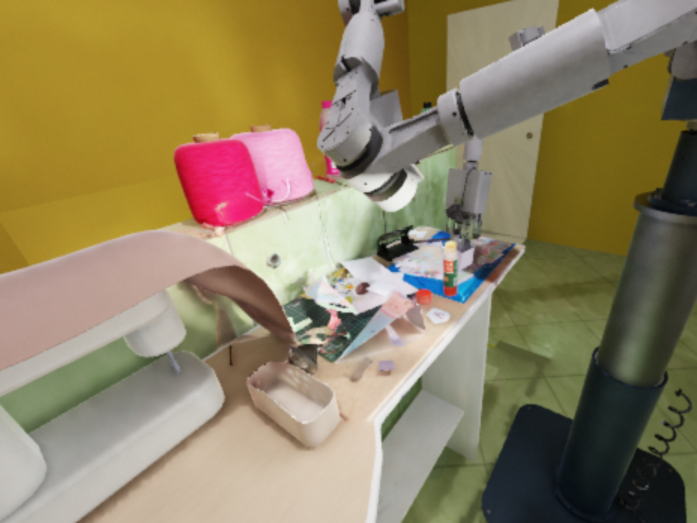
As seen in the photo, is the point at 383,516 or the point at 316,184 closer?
the point at 316,184

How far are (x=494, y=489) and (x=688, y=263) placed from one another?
0.926m

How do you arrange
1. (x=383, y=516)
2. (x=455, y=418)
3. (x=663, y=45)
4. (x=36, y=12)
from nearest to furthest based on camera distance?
(x=663, y=45)
(x=383, y=516)
(x=455, y=418)
(x=36, y=12)

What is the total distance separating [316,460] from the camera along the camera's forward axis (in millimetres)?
421

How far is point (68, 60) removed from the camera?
1.601 meters

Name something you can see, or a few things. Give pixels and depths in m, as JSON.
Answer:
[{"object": "hot pink yarn cone", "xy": [232, 194], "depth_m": 0.609}, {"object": "black hole punch", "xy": [391, 251], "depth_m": 0.912}, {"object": "pinkish-brown cloth", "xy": [71, 296], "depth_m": 0.333}, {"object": "beige basket", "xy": [302, 417], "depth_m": 0.482}, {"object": "open glue stick", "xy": [451, 278], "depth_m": 0.671}]

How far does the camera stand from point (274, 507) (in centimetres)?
38.2

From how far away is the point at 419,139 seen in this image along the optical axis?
33.4 cm

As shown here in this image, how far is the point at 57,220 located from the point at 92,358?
1.540 meters

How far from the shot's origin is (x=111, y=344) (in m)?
0.544

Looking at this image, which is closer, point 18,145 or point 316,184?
point 316,184

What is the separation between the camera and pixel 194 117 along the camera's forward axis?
6.573ft

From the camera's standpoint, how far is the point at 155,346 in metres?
0.452

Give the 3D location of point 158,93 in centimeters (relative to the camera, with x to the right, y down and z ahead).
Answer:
(-96.9, -88.1, 185.7)

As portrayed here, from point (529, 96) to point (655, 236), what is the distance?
1.719ft

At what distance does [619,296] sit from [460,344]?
1.824ft

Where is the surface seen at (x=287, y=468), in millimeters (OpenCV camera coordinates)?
(-71, 262, 420)

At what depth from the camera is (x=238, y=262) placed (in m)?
0.409
